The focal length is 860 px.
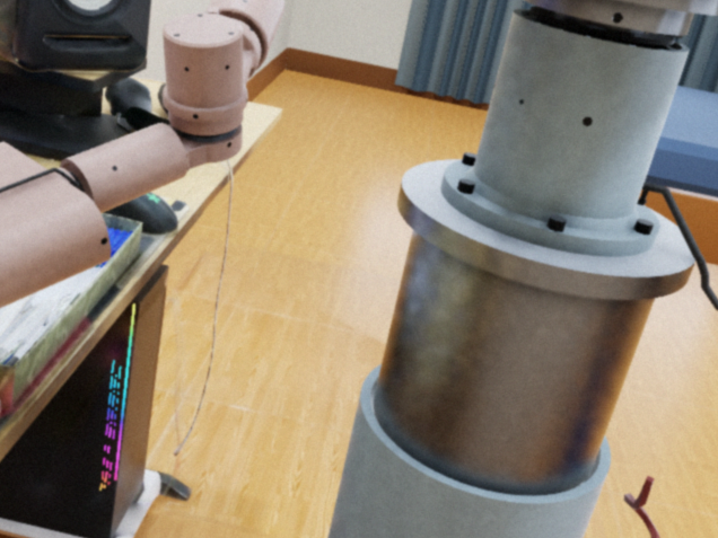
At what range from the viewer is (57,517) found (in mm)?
1443

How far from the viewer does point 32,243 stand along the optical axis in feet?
1.763

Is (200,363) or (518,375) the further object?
(200,363)

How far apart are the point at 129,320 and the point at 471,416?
2.948 ft

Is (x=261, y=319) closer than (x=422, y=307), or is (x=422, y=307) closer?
(x=422, y=307)

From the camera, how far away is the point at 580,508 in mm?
558

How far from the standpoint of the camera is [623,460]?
6.849 ft

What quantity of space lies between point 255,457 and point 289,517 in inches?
7.40

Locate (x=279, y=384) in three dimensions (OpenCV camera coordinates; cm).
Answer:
(-19.3, 28.0, 210.0)

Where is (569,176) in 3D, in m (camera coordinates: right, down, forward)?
(0.117, -0.052, 0.485)

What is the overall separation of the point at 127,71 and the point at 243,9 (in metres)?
0.436

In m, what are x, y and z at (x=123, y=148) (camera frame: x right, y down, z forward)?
(-0.174, -0.089, 0.635)

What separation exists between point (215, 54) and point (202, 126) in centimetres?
6.1

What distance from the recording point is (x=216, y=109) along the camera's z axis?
2.138ft

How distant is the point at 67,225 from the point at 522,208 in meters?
0.287

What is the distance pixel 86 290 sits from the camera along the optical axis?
2.448 ft

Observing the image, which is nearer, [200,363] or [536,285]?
[536,285]

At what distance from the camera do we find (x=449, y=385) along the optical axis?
524 mm

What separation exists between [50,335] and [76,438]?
77.8cm

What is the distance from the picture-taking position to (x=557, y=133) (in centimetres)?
47.8

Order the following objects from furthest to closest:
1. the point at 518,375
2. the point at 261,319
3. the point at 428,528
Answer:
the point at 261,319
the point at 428,528
the point at 518,375

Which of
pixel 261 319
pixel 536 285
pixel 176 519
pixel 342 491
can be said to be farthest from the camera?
pixel 261 319

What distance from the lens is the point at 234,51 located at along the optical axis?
0.636 m
